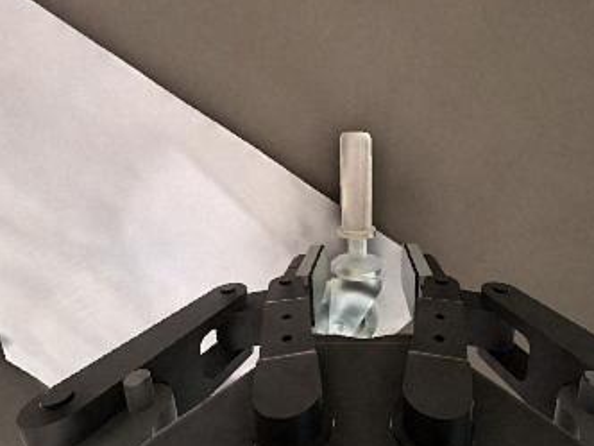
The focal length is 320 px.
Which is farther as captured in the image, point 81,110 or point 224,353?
point 81,110

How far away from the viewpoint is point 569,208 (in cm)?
14.1

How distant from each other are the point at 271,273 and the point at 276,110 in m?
0.09

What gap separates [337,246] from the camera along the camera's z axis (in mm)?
176

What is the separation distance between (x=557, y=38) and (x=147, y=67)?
200mm

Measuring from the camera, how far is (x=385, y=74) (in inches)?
5.78

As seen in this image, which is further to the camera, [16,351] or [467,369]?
[16,351]

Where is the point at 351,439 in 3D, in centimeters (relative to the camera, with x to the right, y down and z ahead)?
(1.0, 3.8, 5.7)

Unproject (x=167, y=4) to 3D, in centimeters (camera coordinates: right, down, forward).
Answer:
(-5.9, -10.6, 16.7)

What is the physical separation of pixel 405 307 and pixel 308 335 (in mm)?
121

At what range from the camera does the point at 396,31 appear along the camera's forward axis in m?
0.14

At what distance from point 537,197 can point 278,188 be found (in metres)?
0.14

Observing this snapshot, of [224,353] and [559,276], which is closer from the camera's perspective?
[224,353]

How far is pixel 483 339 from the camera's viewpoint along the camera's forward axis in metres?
0.10

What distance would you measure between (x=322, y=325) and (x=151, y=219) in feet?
0.36

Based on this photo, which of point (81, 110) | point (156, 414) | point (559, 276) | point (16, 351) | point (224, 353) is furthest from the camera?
point (16, 351)

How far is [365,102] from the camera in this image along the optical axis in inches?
6.05

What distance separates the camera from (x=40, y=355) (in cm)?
26.3

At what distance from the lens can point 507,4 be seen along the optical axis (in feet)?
0.41

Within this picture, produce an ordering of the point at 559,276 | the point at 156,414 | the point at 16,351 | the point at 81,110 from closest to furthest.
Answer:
the point at 156,414
the point at 559,276
the point at 81,110
the point at 16,351

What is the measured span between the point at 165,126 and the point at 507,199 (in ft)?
0.59

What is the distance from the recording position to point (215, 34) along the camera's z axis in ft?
0.54

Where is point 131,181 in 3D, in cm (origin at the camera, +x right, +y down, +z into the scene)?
(-8.5, -2.3, 19.3)
